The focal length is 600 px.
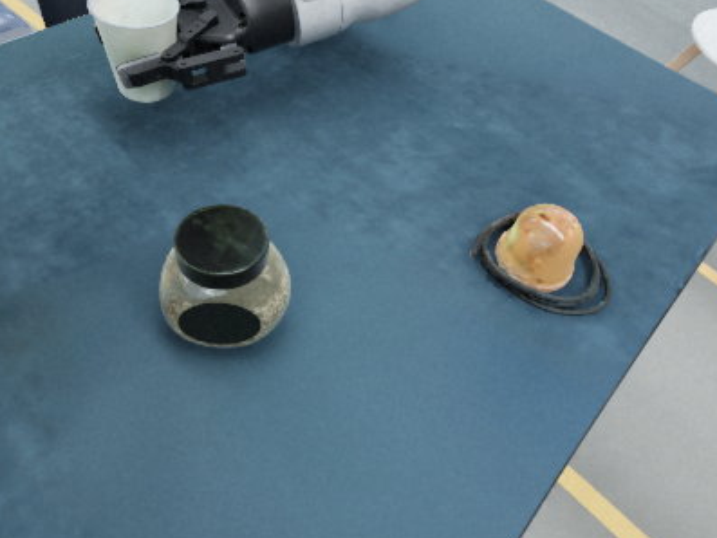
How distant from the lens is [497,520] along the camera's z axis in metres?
0.428

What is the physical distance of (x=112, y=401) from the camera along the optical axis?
0.446 m

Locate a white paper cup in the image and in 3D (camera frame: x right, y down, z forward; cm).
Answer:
[150, 13], at (-19.1, -23.7, 56.4)

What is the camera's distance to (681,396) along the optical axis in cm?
139.3

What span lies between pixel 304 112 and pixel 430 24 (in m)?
0.274

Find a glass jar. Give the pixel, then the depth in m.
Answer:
(251, 302), 0.429 m

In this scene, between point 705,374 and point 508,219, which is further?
point 705,374

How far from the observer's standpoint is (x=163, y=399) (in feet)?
1.482

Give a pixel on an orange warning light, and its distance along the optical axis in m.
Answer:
(555, 239), 0.525 m

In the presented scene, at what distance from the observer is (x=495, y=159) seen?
66.6 centimetres

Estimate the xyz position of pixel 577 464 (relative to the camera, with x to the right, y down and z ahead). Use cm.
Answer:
(46.6, 41.6, 125.8)

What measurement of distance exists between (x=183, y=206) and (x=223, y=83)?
0.189 metres

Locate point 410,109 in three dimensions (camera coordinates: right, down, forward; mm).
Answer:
(63, -188, 700)

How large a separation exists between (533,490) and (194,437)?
252mm

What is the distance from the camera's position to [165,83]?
1.866ft

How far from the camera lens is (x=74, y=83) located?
2.121ft

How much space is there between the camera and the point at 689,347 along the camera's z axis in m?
1.482

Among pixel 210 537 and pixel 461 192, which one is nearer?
pixel 210 537

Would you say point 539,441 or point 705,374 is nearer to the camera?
point 539,441

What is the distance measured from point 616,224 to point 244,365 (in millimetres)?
415
